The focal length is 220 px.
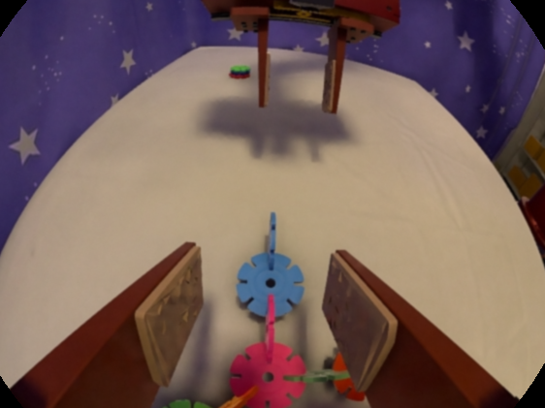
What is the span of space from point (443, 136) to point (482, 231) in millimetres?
188

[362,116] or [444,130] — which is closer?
[362,116]

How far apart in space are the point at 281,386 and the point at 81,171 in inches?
9.66

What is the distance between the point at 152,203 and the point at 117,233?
0.04 meters

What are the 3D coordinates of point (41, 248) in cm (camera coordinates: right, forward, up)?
(-19.2, 10.5, -3.6)

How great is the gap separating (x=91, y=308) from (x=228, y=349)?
3.52 inches

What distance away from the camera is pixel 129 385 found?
2.2cm

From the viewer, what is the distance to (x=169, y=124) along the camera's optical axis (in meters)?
0.21

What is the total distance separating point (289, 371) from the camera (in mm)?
74

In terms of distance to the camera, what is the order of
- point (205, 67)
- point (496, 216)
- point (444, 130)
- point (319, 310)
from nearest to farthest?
point (319, 310)
point (496, 216)
point (444, 130)
point (205, 67)

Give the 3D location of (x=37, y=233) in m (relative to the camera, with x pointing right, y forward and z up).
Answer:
(-0.210, 0.112, -0.025)

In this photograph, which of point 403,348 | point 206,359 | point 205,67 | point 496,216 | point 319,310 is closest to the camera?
point 403,348

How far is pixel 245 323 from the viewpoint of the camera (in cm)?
10.1

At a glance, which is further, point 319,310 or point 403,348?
point 319,310

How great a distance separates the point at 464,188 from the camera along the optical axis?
188mm

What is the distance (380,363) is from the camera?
0.03m

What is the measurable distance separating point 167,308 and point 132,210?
131mm

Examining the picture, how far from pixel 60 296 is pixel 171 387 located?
9.9cm

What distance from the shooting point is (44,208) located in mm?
128

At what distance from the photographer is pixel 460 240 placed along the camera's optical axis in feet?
0.47

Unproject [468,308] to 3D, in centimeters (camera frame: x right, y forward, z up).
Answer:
(14.8, 10.3, -7.8)

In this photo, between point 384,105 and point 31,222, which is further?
point 384,105

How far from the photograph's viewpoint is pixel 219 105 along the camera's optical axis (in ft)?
0.80
